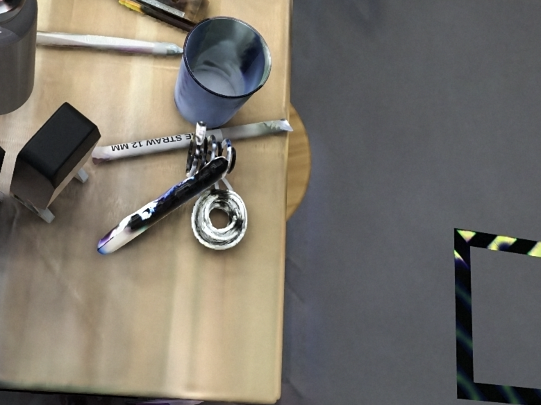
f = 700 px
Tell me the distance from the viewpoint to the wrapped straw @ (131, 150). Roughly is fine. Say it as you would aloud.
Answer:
eighty centimetres
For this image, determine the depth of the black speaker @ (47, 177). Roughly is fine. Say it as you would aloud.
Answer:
sixty-one centimetres
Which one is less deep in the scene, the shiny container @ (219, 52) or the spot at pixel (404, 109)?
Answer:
the shiny container @ (219, 52)
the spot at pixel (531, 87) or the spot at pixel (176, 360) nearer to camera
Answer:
the spot at pixel (176, 360)
